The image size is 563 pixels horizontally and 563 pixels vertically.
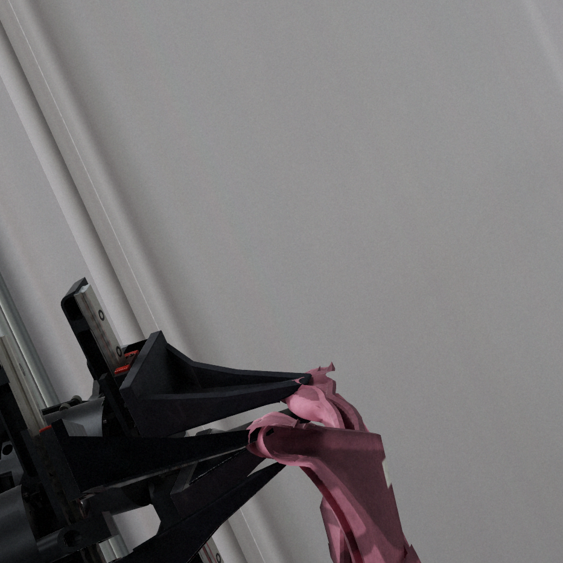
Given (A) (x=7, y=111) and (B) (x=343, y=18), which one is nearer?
(B) (x=343, y=18)

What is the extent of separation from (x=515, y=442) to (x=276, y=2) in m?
0.531

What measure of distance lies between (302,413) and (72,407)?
122 millimetres

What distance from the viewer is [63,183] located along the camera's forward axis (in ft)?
5.512

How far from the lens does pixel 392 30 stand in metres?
1.687

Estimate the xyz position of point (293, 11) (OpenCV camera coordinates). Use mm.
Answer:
(13, -285, 1677)

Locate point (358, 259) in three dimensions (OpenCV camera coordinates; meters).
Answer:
(0.081, -0.023, 1.681)

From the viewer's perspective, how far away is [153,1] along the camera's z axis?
166.4cm

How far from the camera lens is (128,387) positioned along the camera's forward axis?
28.68 inches

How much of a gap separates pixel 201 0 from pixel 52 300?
1.309 feet

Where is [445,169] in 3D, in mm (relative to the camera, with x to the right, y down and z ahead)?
(175, -119, 1691)

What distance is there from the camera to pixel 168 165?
1.664m

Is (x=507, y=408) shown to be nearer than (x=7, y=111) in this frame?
Yes

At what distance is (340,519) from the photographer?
2.017ft

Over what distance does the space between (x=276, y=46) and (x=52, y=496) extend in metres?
1.117

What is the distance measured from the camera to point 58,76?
1.654 m

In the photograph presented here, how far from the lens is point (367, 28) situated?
5.526 ft

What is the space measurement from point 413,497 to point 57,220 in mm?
519

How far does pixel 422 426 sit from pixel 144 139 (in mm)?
421

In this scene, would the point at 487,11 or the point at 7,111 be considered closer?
the point at 487,11

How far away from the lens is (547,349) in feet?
5.576
